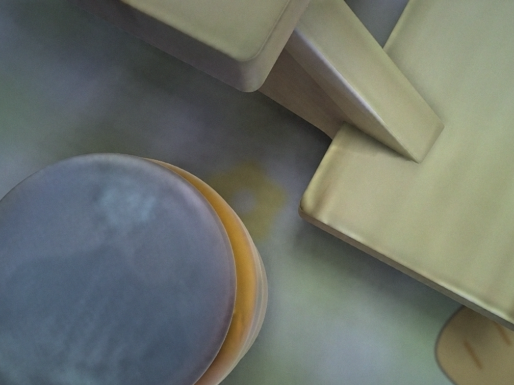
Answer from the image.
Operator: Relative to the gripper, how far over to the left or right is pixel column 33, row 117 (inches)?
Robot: 4in left
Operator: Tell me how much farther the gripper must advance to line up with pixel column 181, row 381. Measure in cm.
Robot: roughly 4cm
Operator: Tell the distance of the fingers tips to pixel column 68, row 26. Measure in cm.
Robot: roughly 20cm
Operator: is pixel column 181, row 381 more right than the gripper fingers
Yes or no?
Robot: no
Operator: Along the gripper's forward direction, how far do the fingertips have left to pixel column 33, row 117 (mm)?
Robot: roughly 159mm
